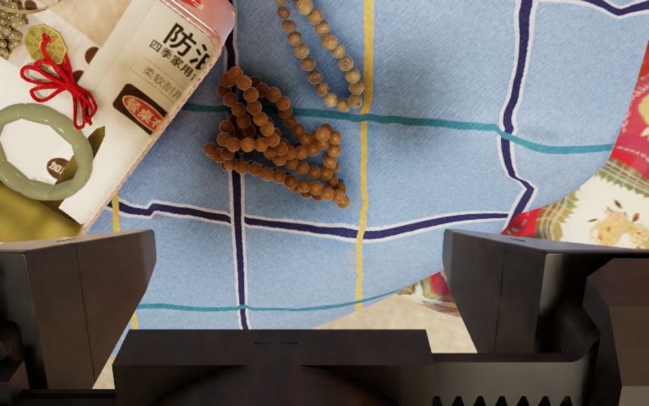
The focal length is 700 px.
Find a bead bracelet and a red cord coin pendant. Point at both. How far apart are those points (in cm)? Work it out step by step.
Bead bracelet: at (341, 104), depth: about 40.1 cm
Red cord coin pendant: at (43, 46), depth: about 39.8 cm
Difference in the image plane: about 17.2 cm
Depth difference = 40.1 - 39.8 = 0.3 cm
Straight-line distance = sqrt(difference in the image plane^2 + depth difference^2) = sqrt(17.2^2 + 0.3^2) = 17.2 cm
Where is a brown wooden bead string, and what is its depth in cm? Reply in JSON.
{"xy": [223, 156], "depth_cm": 41.4}
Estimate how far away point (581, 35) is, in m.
0.37
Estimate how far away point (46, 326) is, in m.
0.15
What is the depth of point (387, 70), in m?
0.39
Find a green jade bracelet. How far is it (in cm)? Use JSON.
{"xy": [84, 173], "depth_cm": 43.7}
